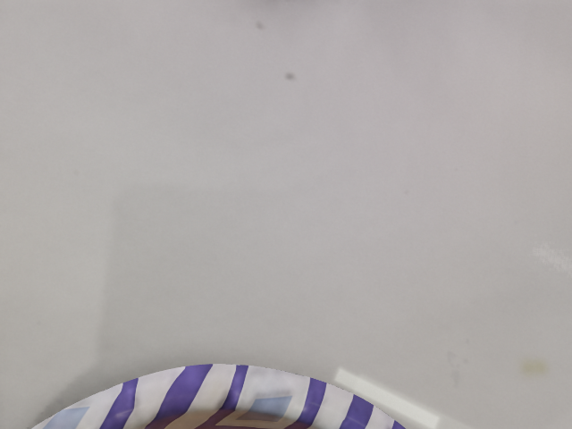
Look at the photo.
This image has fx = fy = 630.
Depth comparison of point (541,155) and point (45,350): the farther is point (541,155).
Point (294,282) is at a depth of 0.205 m.
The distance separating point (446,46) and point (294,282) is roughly 0.106 m.
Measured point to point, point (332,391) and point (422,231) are 0.076 m apart.
